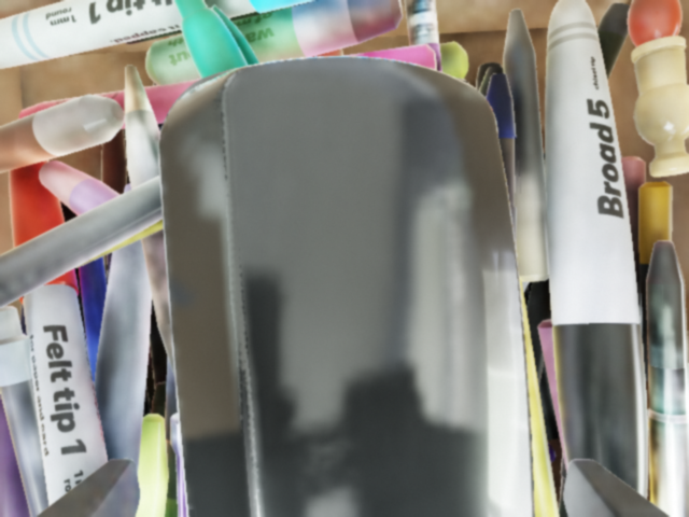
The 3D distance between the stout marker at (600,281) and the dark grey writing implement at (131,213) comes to 102 mm.
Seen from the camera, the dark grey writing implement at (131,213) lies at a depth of 105 mm.
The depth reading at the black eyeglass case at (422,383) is 89 mm.
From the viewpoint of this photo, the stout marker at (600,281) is 120 mm away.
